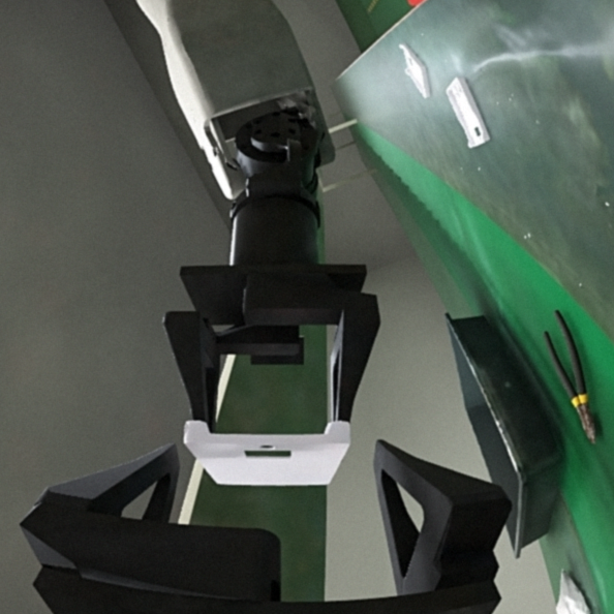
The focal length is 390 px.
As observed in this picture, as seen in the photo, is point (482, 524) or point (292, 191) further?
point (292, 191)

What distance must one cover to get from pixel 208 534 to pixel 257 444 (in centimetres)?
6.5

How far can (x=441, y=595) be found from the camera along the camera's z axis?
0.205 feet

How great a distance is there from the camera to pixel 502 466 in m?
0.815

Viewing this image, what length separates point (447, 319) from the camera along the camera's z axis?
2.856ft

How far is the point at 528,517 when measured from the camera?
21.67 inches

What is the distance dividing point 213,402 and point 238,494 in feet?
0.896

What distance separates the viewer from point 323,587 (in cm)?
53.7

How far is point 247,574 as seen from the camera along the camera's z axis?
0.069 m

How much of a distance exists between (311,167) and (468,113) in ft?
0.987

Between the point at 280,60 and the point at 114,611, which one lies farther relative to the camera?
the point at 280,60

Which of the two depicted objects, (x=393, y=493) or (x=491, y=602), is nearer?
(x=491, y=602)

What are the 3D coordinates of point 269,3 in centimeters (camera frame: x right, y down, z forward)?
(-2.6, -24.0, 24.3)

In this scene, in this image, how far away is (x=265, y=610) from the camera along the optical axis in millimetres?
60

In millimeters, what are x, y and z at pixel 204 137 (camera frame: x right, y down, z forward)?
(-77, -130, 274)

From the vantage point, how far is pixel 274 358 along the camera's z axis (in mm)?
304

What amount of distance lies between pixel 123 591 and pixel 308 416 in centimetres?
73.4
